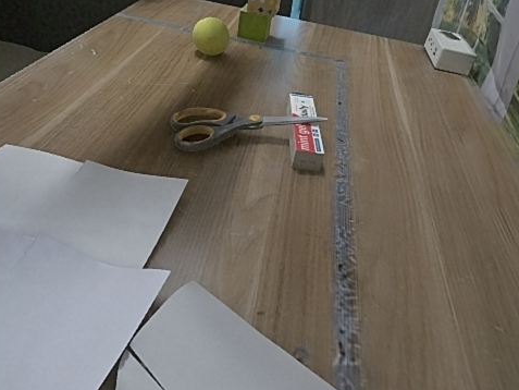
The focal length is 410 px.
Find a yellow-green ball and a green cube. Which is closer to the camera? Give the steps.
Yellow-green ball: pixel (205, 32), depth ≈ 69.2 cm
Green cube: pixel (261, 27), depth ≈ 81.1 cm
Comparison: 69.2 < 81.1
Answer: yellow-green ball
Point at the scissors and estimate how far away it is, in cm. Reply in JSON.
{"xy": [226, 121], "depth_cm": 52.1}
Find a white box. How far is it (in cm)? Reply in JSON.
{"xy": [452, 57], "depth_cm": 83.1}
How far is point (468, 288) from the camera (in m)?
0.384
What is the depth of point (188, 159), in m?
0.479
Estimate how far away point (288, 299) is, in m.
0.345
